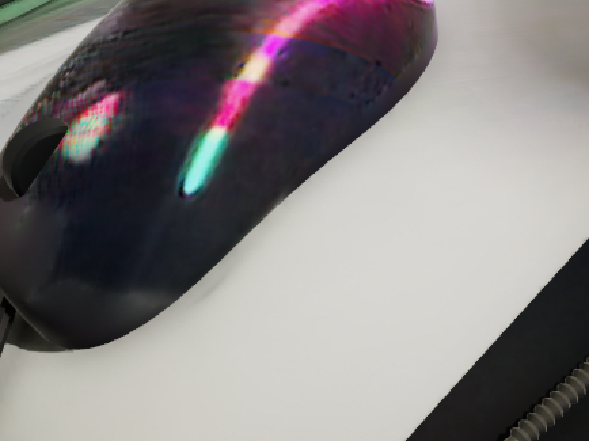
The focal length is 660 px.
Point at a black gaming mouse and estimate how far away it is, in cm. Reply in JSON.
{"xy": [170, 125], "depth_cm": 13.2}
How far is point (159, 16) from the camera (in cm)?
14.5
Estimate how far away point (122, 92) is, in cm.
13.6
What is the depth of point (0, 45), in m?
0.23
